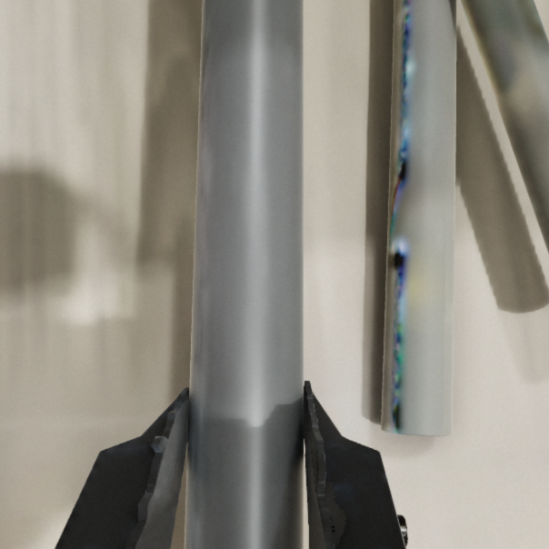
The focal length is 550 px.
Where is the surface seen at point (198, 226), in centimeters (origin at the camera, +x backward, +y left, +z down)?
(-12.9, 1.8, -1.1)

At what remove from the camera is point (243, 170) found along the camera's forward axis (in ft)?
0.408

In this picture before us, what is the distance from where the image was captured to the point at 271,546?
11.3 cm

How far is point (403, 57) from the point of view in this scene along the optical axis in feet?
0.673

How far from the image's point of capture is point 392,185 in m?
0.201

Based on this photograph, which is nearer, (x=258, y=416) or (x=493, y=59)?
(x=258, y=416)

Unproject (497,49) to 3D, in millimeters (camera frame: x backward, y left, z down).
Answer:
(-189, -77, -78)

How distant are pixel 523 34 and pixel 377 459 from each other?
0.514 feet

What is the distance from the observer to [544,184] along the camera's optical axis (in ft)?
0.595

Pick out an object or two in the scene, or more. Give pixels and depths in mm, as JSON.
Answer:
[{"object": "long gray pipe", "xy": [267, 269], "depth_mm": 122}]

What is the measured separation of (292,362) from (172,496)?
37 millimetres

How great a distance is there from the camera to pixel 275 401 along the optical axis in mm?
118

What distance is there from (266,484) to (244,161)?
0.231ft

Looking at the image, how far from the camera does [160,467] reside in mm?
97

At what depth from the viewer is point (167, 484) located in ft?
0.340

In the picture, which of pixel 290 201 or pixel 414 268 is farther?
pixel 414 268

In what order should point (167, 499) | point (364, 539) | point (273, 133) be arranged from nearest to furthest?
point (364, 539) < point (167, 499) < point (273, 133)
